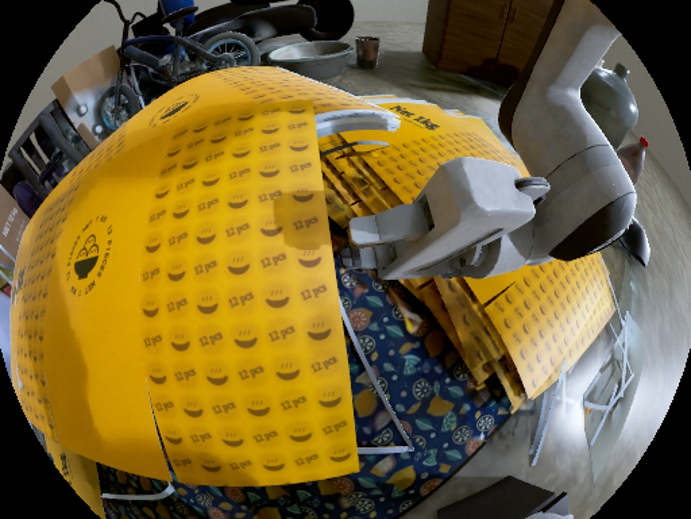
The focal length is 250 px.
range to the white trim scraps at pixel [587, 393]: 27.4 centimeters.
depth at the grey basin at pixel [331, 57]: 75.1 centimeters.
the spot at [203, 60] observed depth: 74.3 centimeters.
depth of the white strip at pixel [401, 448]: 28.1 centimeters.
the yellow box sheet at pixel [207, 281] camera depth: 17.9 centimeters.
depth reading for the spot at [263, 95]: 28.8 centimeters.
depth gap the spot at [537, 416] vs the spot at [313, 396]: 10.4 centimeters.
